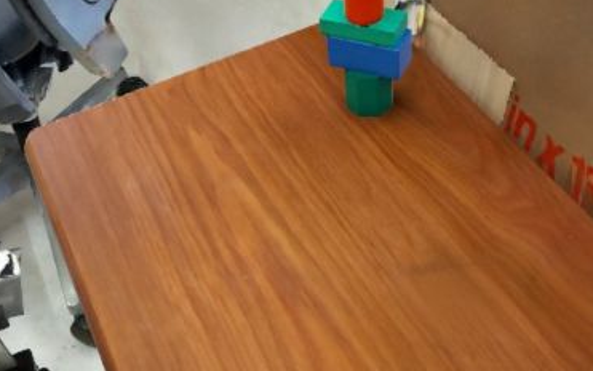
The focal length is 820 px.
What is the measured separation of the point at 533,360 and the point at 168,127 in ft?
1.15

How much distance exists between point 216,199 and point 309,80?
0.15 m

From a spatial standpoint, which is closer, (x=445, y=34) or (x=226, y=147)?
(x=226, y=147)

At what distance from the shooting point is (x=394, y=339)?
524 millimetres

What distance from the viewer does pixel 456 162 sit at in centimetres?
62.7

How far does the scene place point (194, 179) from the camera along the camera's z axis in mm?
643

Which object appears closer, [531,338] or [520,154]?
[531,338]

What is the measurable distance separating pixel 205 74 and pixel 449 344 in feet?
1.13

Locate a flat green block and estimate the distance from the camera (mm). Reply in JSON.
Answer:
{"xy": [373, 32], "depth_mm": 616}

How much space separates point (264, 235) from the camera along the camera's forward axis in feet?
1.95

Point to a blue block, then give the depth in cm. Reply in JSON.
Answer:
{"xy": [394, 61], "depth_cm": 62.5}

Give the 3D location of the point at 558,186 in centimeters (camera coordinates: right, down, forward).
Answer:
(19.1, 0.1, 60.0)

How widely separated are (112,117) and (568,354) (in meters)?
0.41

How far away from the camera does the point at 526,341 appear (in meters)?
0.51

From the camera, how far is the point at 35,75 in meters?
1.21

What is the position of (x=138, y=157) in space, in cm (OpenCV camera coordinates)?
(-12.8, -2.3, 66.7)

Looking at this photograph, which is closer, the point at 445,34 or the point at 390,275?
the point at 390,275

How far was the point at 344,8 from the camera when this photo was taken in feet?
2.08

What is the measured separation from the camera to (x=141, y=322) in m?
0.55
